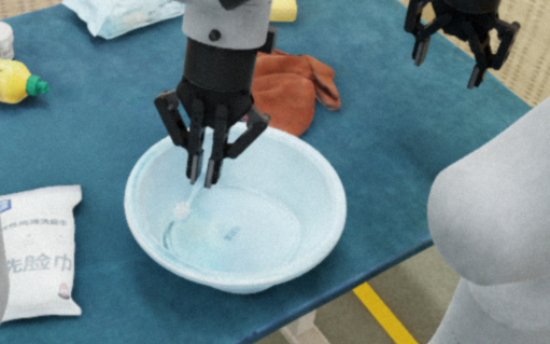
Going straight from pixel (x=429, y=155) to the light blue toothbrush at (x=181, y=208) covers 18.5 inches.
Pixel (x=223, y=247) and the light blue toothbrush at (x=181, y=208) differ in depth, and the closer of them is the light blue toothbrush at (x=181, y=208).
From where the picture was taken, pixel (x=433, y=139) is about 46.7 inches away.
From pixel (x=433, y=139) to pixel (x=436, y=228) it is 23.7 inches.
Comparing how far pixel (x=479, y=206) and pixel (x=465, y=82) are from the camera, the nearer is pixel (x=479, y=206).
The z-distance from the camera to pixel (x=436, y=228) is 23.7 inches.
